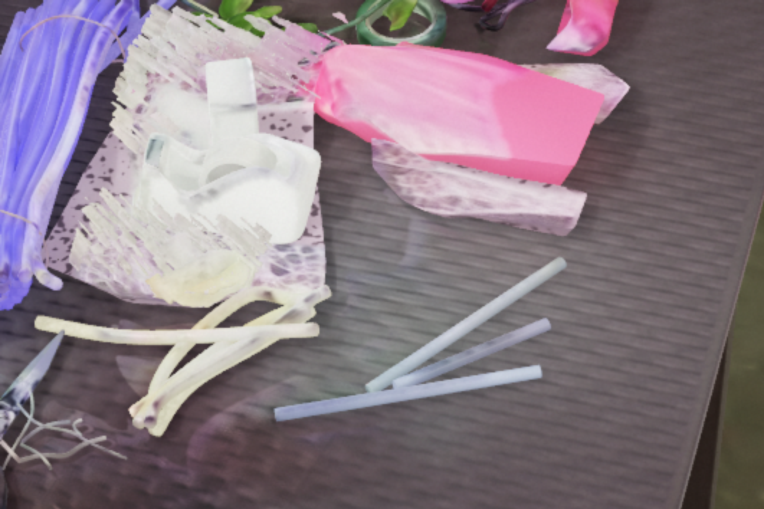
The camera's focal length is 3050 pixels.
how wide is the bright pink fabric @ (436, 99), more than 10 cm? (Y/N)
N
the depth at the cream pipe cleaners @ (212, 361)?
Looks like 177 cm.
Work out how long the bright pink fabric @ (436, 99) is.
Looks like 17 cm.
